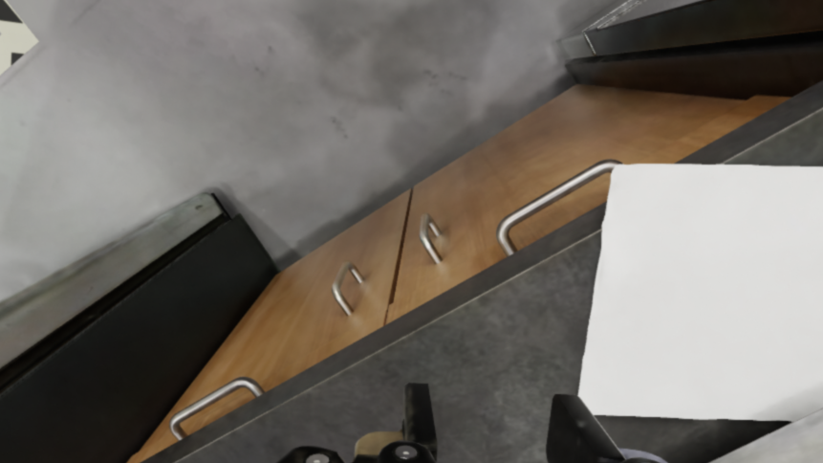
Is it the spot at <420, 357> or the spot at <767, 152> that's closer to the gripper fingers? The spot at <420, 357>.
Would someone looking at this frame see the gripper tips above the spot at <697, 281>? No.
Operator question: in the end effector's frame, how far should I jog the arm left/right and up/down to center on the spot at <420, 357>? Left 0.5 inches; down 2.0 inches.
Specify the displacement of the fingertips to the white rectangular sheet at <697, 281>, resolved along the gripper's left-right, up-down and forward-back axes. Right 5.7 inches; up 0.2 inches; forward 6.6 inches.
